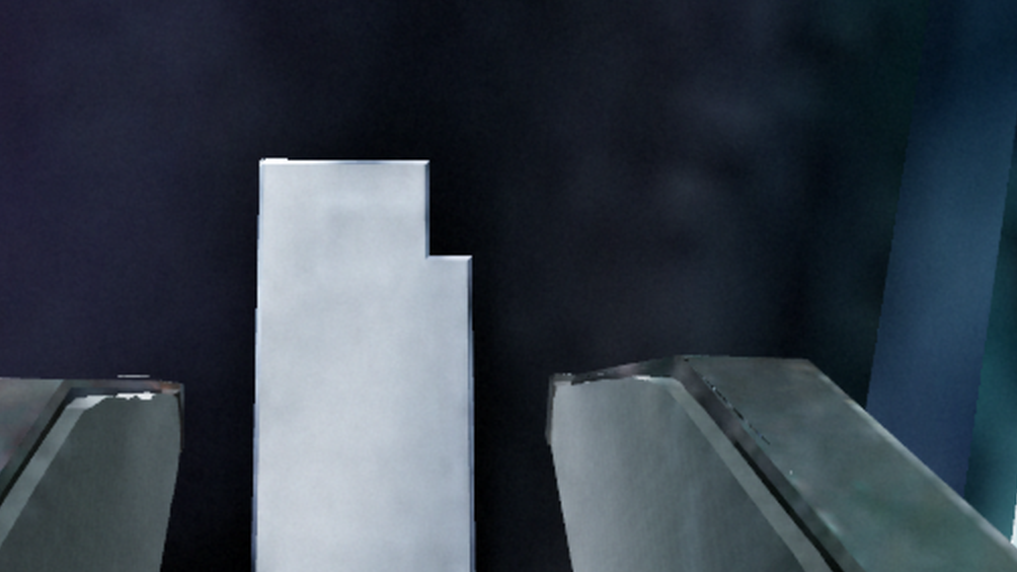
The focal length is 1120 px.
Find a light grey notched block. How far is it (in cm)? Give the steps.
Pixel: (377, 461)
Opposite edges: (255, 403), (474, 403)
Apparent size = 474 - 255 = 219 px
Actual size ≈ 1.9 cm
Depth = focal length * actual size / apparent size = 1120 * 1.9 / 219 = 9.7 cm
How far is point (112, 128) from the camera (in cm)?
10.6
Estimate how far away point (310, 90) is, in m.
0.107
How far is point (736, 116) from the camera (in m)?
0.107
